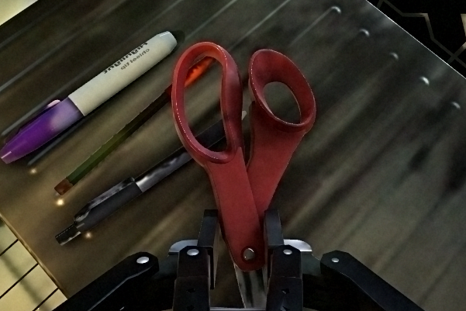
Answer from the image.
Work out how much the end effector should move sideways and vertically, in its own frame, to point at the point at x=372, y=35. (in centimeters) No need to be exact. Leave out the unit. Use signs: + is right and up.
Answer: (+10, +9)
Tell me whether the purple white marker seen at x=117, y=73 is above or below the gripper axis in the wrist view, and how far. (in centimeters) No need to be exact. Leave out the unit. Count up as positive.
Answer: +6
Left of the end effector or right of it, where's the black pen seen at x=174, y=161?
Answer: left
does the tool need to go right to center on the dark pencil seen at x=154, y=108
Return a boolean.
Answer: False
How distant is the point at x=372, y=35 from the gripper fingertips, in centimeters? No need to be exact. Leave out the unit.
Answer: 19
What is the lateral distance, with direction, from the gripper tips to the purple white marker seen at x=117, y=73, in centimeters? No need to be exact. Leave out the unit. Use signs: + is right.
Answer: -8
